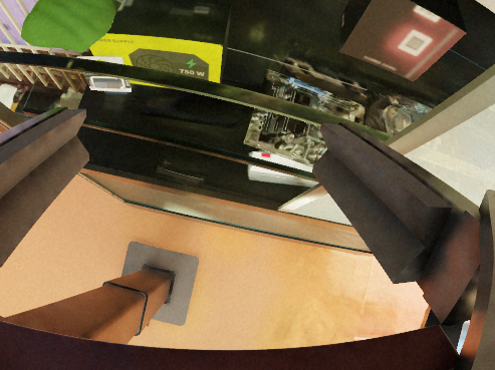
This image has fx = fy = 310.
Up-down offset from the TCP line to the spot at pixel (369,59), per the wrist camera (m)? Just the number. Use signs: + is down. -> -0.034
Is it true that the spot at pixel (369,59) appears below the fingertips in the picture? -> no
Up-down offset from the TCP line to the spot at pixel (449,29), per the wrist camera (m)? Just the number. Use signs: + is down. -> -0.091
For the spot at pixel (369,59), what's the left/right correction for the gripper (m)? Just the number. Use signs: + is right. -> +0.235
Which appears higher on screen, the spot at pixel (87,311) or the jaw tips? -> the jaw tips
